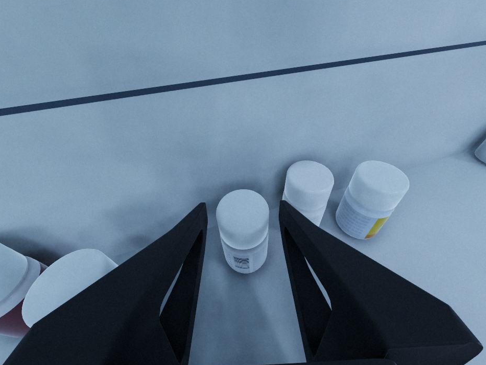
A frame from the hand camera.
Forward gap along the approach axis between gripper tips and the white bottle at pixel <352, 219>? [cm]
1.0 centimetres
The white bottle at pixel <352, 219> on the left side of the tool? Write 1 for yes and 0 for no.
0
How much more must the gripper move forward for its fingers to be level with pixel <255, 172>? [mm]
24 millimetres
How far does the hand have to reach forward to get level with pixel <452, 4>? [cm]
2.9 centimetres
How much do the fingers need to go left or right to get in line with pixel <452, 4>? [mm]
105 millimetres to the right
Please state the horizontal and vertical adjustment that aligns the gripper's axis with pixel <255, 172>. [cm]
0.9 centimetres to the right, 1.1 centimetres up
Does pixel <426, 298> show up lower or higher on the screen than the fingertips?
lower
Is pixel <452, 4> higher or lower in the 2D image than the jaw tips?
higher
